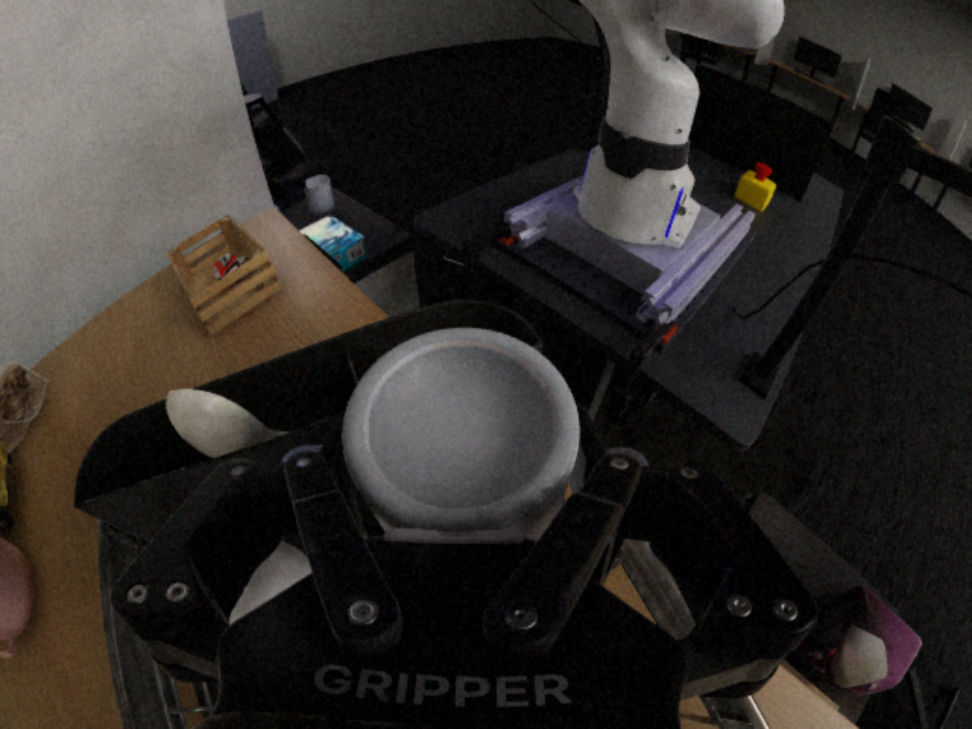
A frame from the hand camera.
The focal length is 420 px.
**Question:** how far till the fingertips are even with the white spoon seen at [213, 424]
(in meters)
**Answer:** 0.010 meters

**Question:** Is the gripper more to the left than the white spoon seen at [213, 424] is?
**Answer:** No

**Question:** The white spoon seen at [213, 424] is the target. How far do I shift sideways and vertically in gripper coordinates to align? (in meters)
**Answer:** Left by 0.124 meters, down by 0.013 meters

